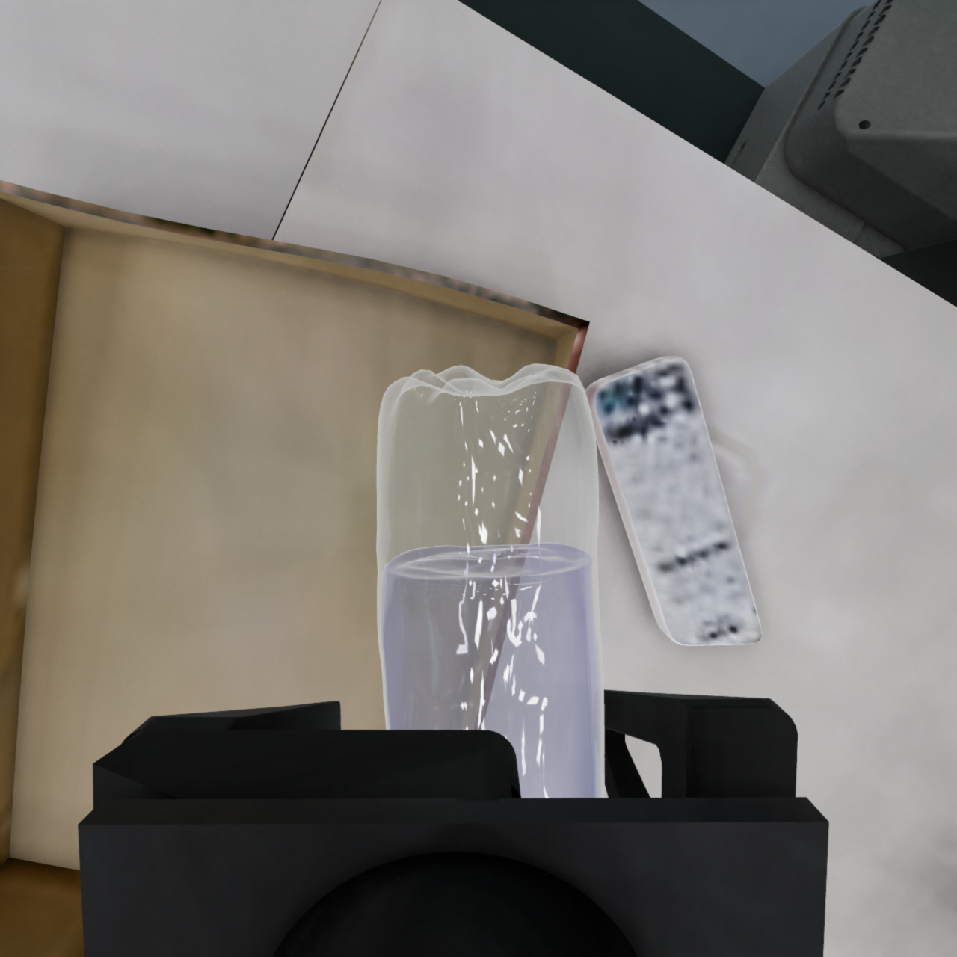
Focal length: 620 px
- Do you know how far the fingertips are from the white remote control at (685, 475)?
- 157 mm
